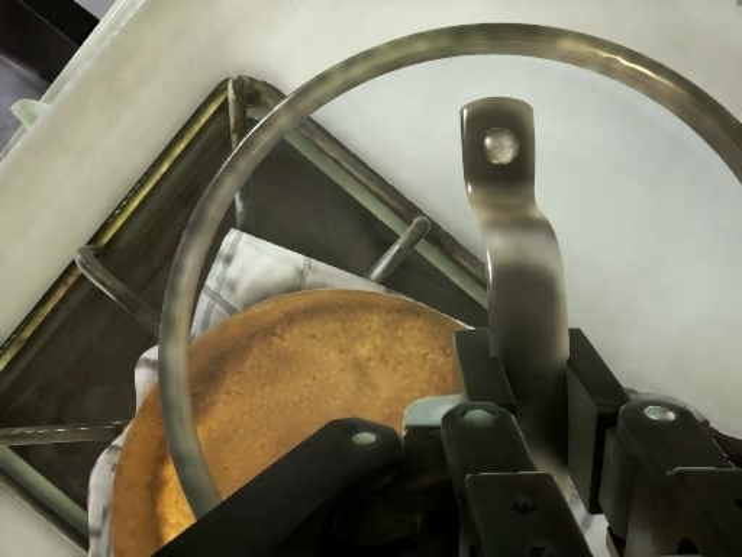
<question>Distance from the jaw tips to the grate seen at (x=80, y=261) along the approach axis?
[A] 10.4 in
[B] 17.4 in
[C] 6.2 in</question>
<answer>C</answer>
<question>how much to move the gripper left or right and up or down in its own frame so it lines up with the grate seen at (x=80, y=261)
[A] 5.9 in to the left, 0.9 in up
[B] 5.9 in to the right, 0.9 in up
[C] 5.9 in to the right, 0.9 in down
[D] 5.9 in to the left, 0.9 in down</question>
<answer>D</answer>
